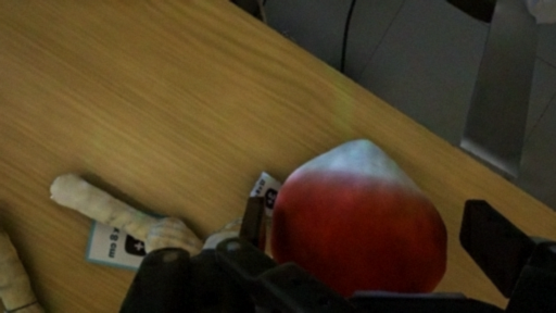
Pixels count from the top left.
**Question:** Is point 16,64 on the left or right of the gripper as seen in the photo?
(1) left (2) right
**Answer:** 1

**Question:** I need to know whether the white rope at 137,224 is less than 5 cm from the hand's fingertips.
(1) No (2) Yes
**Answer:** 1

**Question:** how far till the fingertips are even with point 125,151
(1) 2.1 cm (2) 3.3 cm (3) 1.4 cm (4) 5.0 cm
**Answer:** 2

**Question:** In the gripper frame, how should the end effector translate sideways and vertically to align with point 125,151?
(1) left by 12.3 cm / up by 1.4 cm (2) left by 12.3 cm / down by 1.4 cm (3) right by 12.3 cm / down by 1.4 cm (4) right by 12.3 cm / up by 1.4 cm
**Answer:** 1

